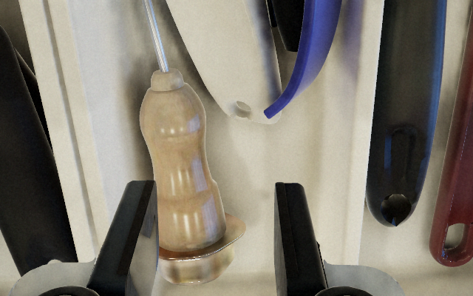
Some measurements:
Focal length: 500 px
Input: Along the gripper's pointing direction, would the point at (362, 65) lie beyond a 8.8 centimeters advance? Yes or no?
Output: No
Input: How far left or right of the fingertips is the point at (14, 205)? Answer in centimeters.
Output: left 7.6
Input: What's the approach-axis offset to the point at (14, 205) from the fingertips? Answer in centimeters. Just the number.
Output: 5.9
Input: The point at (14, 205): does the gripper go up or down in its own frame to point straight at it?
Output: down
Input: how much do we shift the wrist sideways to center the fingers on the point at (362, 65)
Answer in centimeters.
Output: right 4.3
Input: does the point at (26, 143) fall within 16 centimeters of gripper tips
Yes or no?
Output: Yes
